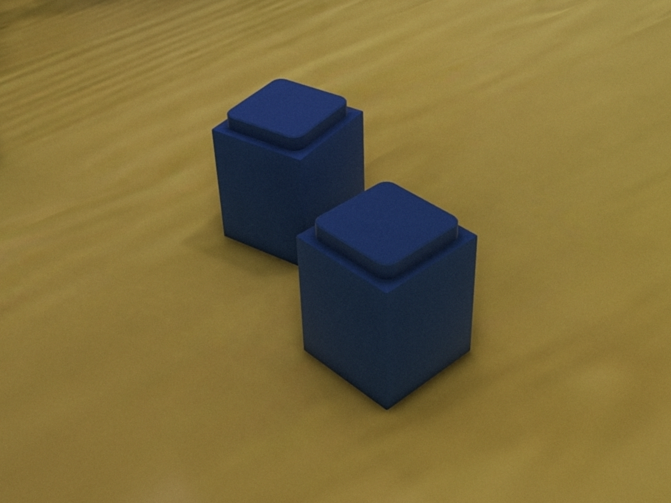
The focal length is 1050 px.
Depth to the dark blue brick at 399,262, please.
24.4 cm
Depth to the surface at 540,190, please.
34.1 cm
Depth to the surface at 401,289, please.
24.5 cm
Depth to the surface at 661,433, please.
25.6 cm
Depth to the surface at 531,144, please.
36.4 cm
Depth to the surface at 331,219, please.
25.8 cm
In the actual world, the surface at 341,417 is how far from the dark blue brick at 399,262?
4.6 cm
